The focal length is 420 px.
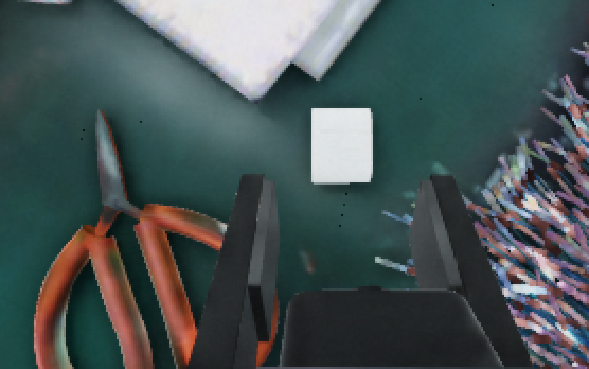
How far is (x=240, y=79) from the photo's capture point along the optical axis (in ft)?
0.52

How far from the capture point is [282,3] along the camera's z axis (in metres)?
0.16

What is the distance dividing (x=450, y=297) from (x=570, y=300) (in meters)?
0.13

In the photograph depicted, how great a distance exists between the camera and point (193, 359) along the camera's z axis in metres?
0.08

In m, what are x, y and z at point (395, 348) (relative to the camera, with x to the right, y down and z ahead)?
(0.011, 0.017, 0.044)

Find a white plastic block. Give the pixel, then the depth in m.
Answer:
(333, 136), 0.157 m

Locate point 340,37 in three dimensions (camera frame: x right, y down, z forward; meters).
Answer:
(0.020, -0.062, 0.170)

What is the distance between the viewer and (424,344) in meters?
0.04

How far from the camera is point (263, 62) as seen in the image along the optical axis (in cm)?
15.9

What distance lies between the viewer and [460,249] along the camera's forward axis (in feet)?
0.32

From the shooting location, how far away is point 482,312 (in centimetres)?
8.6

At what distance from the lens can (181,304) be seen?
172 millimetres
